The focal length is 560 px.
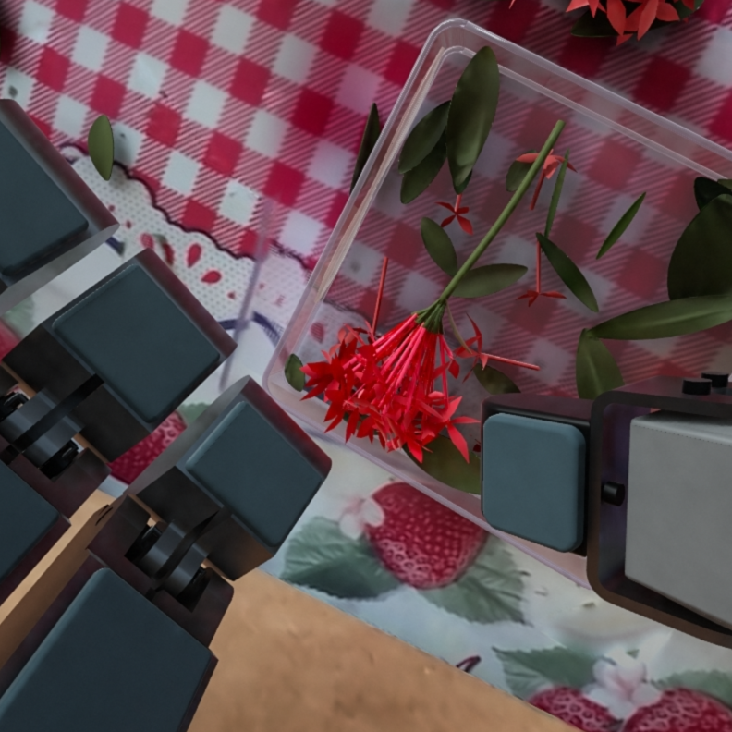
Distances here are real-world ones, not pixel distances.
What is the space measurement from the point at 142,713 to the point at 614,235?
14.7cm

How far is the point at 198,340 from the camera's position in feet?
0.326

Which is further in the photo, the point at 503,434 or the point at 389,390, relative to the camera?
the point at 389,390

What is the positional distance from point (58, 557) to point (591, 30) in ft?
0.540

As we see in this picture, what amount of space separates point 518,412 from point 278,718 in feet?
0.297

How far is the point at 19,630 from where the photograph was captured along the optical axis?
2.91 inches

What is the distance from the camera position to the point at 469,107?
0.145 m

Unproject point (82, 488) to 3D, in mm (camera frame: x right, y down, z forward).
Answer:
(-46, 20, 90)

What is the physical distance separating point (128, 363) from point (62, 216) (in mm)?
25

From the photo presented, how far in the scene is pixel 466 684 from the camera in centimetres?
16.2

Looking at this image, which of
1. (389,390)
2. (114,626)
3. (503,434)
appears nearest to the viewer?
(114,626)

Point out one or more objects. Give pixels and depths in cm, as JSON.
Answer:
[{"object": "red flower sprig", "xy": [383, 389], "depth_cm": 15.1}, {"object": "green leaf cuttings", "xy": [718, 255], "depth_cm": 14.4}]

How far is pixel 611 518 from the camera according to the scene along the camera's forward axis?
0.095 metres

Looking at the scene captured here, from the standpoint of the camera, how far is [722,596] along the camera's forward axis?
0.079 meters

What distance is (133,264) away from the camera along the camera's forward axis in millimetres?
95

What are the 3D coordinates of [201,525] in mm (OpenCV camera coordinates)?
(-30, 29, 101)

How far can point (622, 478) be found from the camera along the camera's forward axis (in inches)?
3.82

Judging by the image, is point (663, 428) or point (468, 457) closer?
point (663, 428)
